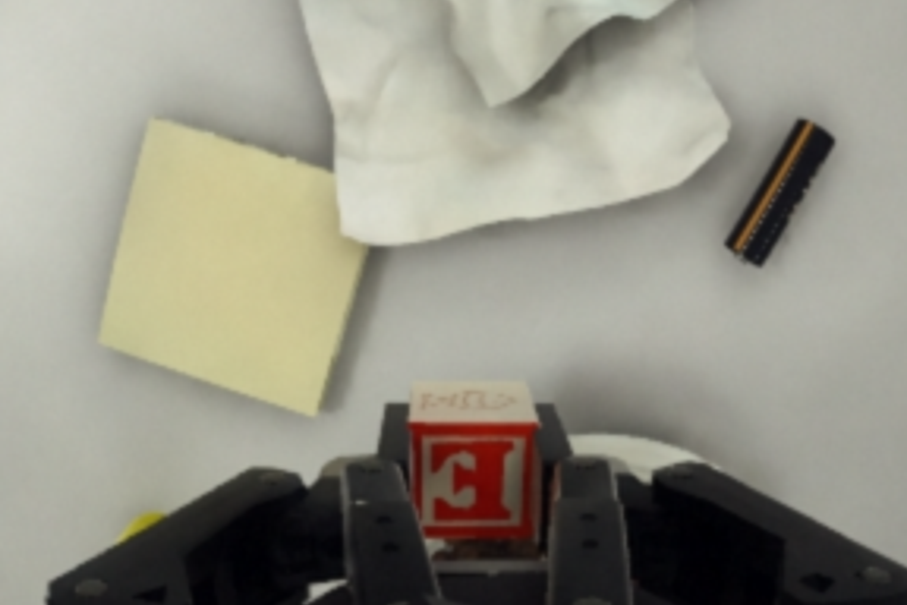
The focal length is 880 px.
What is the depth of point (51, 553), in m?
0.302
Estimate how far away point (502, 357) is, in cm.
28.4
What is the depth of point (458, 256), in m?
0.278
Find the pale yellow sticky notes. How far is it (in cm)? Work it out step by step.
Pixel: (240, 278)
Endpoints: (122, 232), (352, 302)
Size in the image = √((352 − 122)² + (302 − 232)²) = 240 px
Physical size ≈ 7.7 cm
Distance = focal length × physical size ÷ size in the image = 880 × 7.7 ÷ 240 = 28.2 cm
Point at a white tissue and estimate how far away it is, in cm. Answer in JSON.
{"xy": [577, 118], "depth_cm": 25.8}
